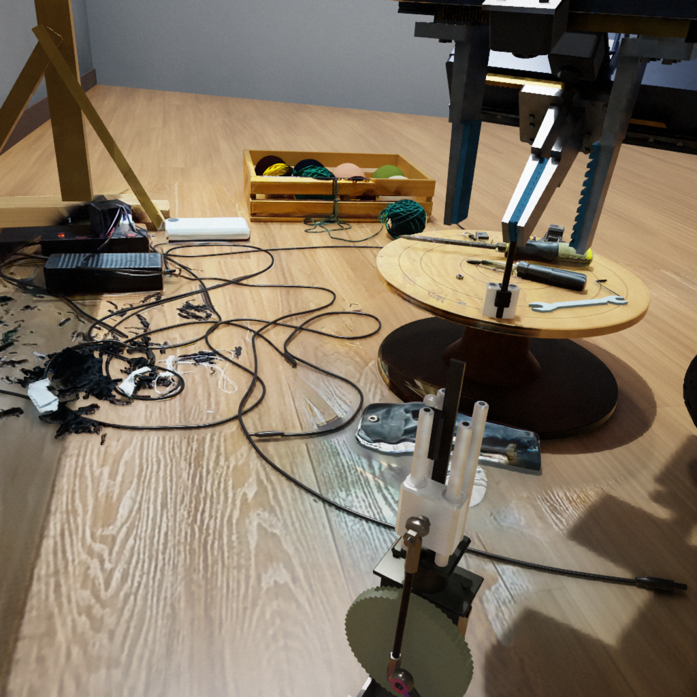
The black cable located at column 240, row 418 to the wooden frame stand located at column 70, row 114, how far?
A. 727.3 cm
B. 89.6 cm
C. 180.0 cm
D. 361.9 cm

B.

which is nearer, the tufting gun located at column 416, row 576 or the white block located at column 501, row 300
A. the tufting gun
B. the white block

A.

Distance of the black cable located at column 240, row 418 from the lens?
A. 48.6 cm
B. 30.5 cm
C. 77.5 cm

C.

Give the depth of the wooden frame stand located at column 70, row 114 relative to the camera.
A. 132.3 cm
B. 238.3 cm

A.

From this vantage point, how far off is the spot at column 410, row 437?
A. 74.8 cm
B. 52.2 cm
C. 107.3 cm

A.

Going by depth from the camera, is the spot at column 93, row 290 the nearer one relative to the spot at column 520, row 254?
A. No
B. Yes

A.

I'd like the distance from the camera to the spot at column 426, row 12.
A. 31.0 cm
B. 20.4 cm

A.

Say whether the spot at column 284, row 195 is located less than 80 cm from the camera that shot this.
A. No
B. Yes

A.

